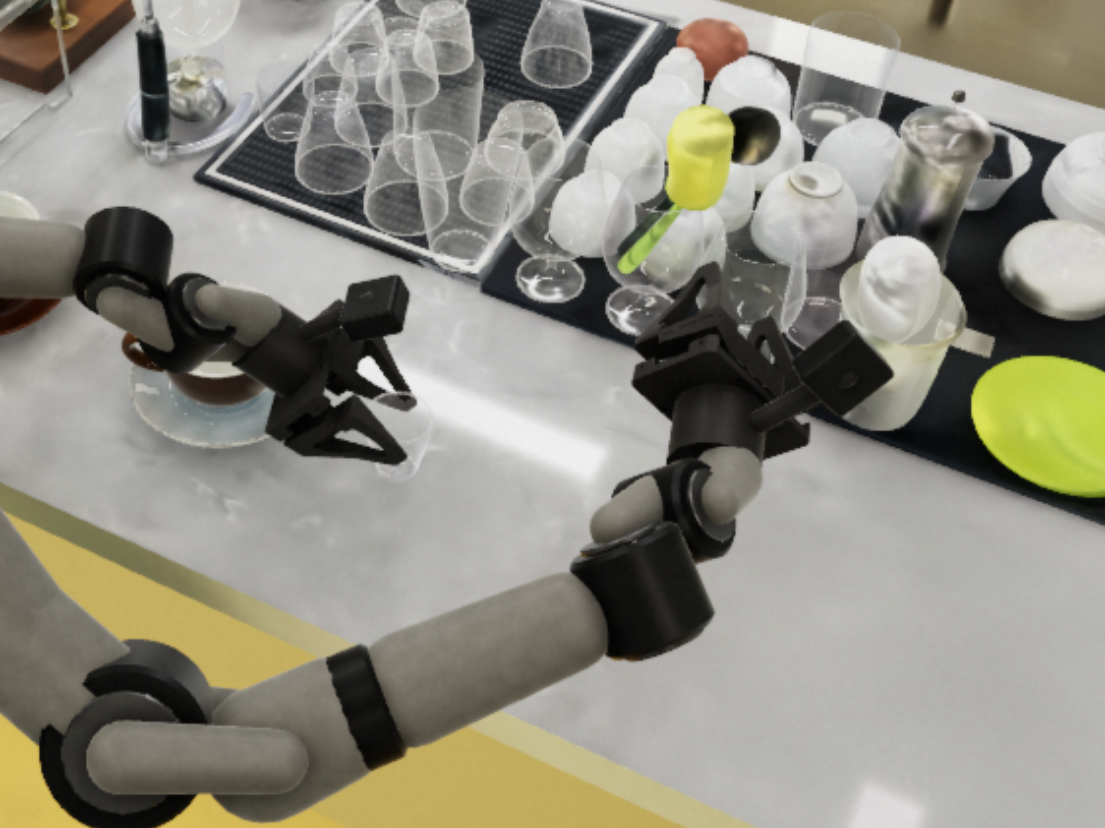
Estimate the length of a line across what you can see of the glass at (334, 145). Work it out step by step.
Physical size ≈ 9.6 cm
Edge pixels: (334, 90), (334, 194)
Size in pixels = 194 - 90 = 104 px
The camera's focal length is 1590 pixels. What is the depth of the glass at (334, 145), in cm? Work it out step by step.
Depth = focal length · physical size / size in pixels = 1590 · 9.6 / 104 = 146.8 cm
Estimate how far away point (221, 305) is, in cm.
109.8
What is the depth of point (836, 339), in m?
0.91
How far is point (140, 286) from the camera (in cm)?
108.5
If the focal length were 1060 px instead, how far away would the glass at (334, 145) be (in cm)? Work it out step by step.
Depth = focal length · physical size / size in pixels = 1060 · 9.6 / 104 = 97.8 cm
